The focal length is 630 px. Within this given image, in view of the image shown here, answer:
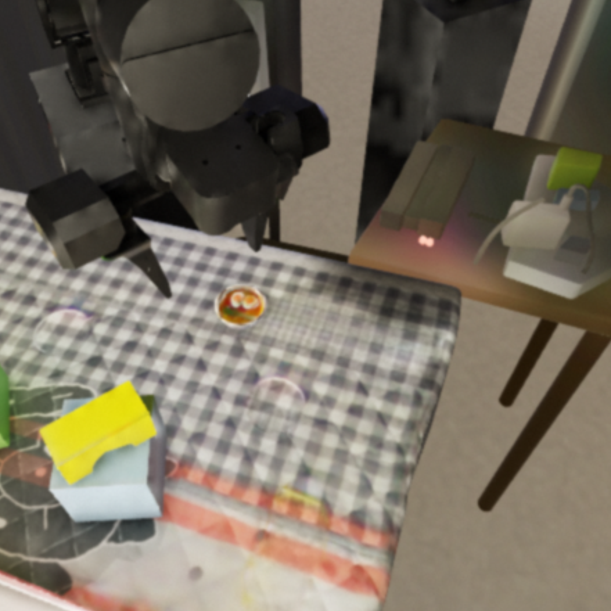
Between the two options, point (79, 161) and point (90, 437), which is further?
point (79, 161)

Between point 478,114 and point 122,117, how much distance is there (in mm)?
753

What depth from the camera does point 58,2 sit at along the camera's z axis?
57.2 cm

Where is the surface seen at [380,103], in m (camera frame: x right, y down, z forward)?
(0.119, -0.326, 1.018)

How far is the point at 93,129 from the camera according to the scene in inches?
26.60

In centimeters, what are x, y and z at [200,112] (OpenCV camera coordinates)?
(-4.4, -8.1, 26.0)

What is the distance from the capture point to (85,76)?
67.5 cm

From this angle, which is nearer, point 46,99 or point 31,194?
point 31,194

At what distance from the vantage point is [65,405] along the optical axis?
406 mm

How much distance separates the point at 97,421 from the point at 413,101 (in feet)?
2.390

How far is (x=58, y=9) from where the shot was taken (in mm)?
580

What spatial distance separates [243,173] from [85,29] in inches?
16.56

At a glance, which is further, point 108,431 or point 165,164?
point 108,431

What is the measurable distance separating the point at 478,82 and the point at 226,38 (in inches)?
29.92

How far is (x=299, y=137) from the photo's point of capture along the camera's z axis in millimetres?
332

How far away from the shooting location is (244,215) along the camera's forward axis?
13.09 inches

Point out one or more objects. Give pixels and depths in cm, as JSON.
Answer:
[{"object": "yellow block", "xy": [72, 450], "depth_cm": 35.9}, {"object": "small bowl", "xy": [243, 312], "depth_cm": 50.7}]

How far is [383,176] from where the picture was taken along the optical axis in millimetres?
1102
